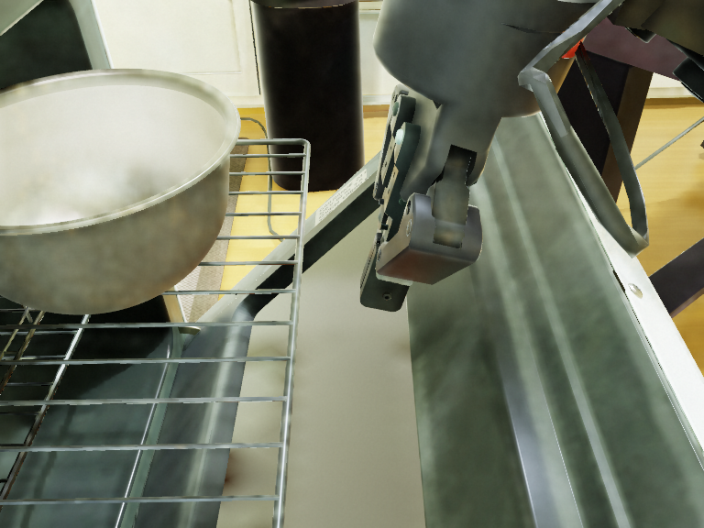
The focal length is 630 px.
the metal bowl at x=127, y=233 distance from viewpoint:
30.2 cm
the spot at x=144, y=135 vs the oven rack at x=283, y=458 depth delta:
13.6 cm
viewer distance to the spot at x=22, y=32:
48.1 cm
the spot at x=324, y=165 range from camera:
152.6 cm
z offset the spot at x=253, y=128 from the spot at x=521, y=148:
142.2 cm
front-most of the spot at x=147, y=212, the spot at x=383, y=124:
the spot at x=147, y=212
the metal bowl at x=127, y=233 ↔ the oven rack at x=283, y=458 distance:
13.0 cm
